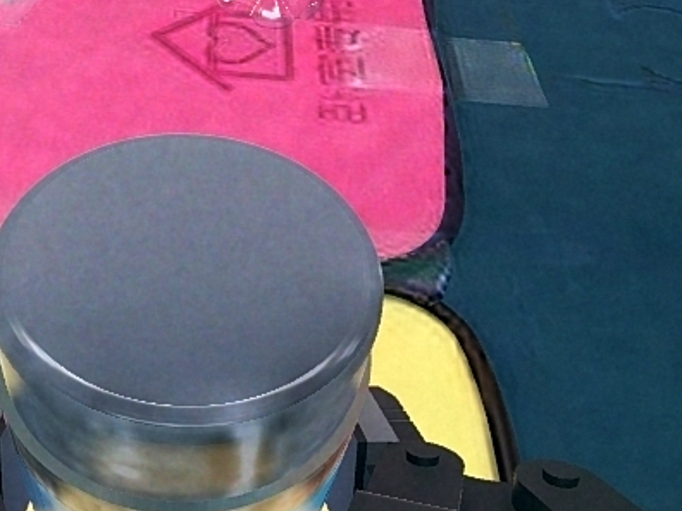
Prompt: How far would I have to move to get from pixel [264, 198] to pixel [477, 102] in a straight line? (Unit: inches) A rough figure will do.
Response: 13 in

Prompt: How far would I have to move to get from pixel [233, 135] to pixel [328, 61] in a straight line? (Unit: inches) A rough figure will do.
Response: 3 in

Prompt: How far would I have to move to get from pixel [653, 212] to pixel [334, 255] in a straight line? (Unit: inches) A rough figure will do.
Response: 13 in

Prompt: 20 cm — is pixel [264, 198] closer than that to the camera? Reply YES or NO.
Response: YES

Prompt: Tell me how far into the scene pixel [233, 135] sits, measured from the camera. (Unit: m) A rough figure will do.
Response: 0.37 m

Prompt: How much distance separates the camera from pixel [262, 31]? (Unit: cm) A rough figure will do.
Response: 42 cm

